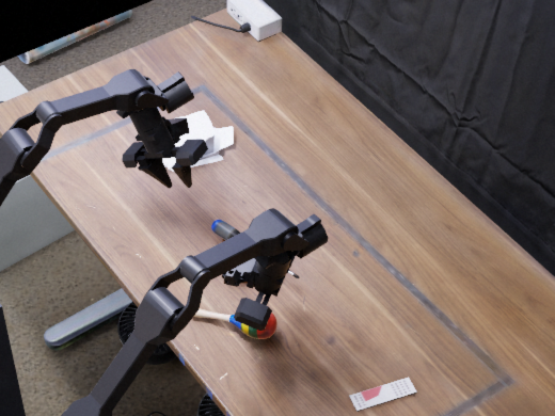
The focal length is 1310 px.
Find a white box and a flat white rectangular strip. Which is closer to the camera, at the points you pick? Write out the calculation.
White box: pixel (256, 14), depth ≈ 318.5 cm
Flat white rectangular strip: pixel (381, 397), depth ≈ 248.4 cm
Compare the depths: 248.4 < 318.5
Answer: flat white rectangular strip
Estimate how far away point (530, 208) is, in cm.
280.3
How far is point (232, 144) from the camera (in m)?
2.95
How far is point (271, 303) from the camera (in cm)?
264.6
